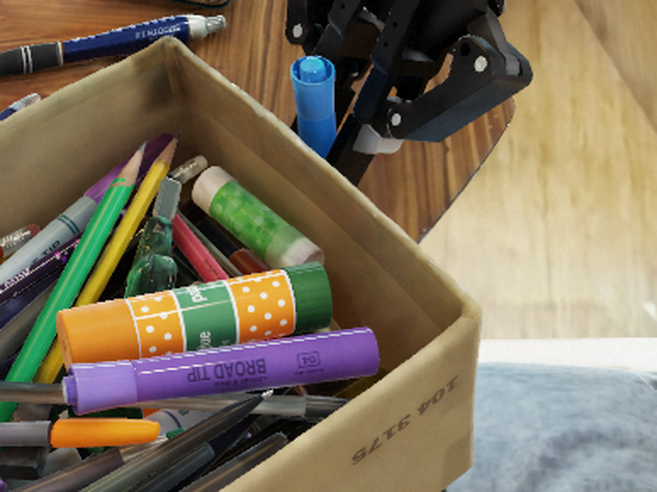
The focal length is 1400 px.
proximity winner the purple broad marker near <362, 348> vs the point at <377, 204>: purple broad marker near <362, 348>
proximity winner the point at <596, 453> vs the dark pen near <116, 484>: dark pen near <116, 484>
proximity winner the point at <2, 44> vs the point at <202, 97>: point at <202, 97>
